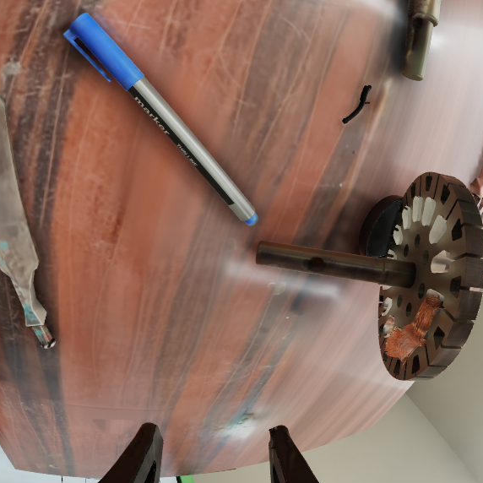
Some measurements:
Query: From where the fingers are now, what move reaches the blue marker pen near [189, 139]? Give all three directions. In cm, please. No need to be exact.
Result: 1 centimeter to the left, 10 centimeters up, 8 centimeters forward.
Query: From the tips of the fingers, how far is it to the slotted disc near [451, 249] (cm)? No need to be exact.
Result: About 13 centimeters.
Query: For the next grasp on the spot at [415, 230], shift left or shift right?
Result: Right.
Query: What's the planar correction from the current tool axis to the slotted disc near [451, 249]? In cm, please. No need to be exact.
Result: To center the slotted disc near [451, 249] on the tool axis, the gripper moves 11 centimeters to the right and 5 centimeters up.
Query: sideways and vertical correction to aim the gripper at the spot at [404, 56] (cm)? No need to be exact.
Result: 12 centimeters to the right, 16 centimeters up.
